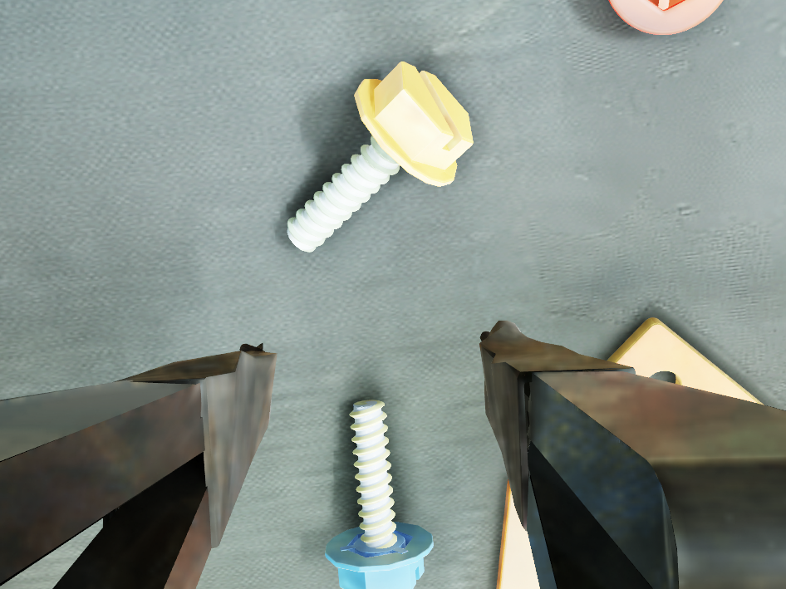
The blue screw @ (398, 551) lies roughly 0.14 m from the fingertips.
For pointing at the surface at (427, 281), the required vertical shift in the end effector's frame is down.
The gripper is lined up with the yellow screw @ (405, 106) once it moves 0.00 m to the right and 0.02 m up.
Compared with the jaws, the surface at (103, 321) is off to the left.
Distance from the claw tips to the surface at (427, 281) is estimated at 0.11 m.
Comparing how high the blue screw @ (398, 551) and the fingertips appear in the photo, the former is lower.
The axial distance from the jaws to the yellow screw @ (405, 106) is 0.08 m.
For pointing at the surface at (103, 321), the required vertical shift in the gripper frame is down.
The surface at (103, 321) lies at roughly 0.25 m from the camera.
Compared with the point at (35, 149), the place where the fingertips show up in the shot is lower.
